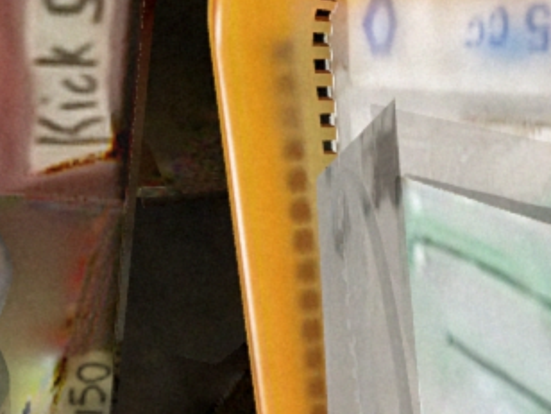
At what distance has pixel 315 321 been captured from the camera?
0.278 metres

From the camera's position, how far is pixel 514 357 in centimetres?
20.8

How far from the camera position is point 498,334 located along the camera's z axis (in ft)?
0.695

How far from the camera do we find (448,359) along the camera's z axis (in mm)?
234

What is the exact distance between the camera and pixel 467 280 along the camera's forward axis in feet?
0.718
